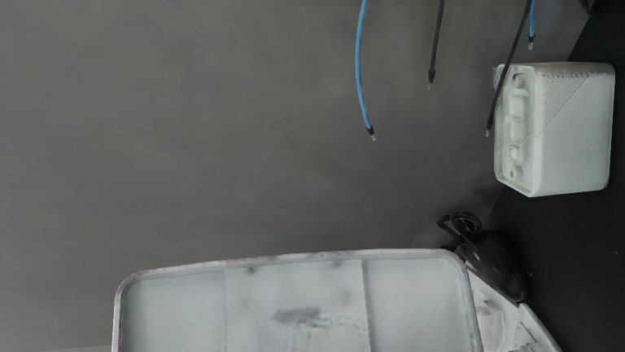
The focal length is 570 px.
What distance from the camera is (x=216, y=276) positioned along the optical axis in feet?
0.440

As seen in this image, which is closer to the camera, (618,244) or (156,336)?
(156,336)

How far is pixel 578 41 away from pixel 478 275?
241 millimetres

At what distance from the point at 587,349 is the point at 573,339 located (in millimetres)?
19

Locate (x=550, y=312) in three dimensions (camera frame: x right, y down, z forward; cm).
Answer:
(18.7, 10.7, 44.4)

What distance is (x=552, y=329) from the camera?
44.4 cm

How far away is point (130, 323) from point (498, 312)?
0.445 metres

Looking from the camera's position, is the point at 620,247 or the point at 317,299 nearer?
the point at 317,299

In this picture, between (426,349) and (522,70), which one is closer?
(426,349)

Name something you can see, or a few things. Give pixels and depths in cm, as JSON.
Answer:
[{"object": "white electrical box", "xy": [539, 147], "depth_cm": 34.1}]

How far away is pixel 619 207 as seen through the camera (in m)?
0.345

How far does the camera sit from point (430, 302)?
13.2 centimetres

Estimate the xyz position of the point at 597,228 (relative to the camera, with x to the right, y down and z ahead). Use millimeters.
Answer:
(186, 34, 370)

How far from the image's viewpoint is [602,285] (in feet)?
1.211

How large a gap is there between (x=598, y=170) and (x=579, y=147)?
2.0 cm

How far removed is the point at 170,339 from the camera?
5.06 inches

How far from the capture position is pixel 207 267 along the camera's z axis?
5.14 inches

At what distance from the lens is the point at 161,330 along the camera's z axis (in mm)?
129
